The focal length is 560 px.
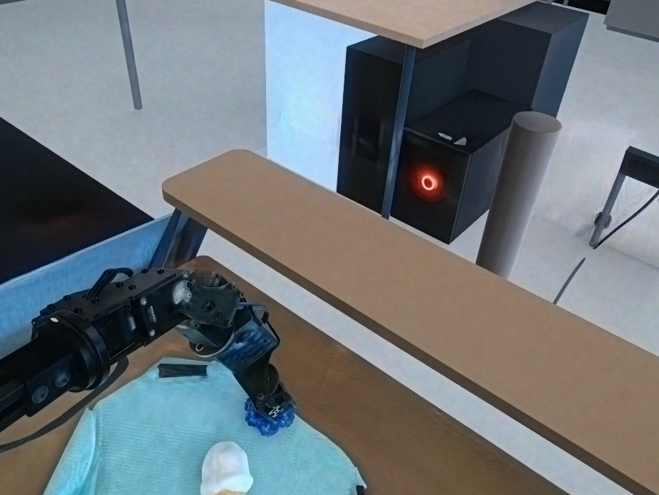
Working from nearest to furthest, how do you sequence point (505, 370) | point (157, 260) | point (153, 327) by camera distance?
point (153, 327)
point (505, 370)
point (157, 260)

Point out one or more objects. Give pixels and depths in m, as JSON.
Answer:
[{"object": "grey cylinder", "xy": [540, 141], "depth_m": 1.348}]

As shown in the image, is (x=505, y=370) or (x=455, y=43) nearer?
(x=505, y=370)

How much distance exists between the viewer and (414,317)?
0.480 meters

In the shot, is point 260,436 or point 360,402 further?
point 360,402

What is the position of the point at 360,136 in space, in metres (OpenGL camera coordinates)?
(0.109, 0.389, -1.960)

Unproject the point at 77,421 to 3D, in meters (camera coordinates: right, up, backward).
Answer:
(-0.236, -0.162, -0.532)

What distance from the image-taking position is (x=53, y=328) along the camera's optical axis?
30.5cm

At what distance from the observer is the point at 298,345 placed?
617mm

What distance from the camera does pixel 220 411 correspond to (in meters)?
0.544

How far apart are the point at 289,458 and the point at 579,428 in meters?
0.249

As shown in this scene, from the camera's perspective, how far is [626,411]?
41.4cm

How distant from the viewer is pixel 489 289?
512mm

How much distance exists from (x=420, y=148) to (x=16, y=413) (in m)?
1.671

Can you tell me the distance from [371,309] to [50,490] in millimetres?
301

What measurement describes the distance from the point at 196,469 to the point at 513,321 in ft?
1.003

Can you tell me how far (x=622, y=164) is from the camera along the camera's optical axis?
74.73 inches

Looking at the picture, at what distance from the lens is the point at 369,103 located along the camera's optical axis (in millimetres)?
1866
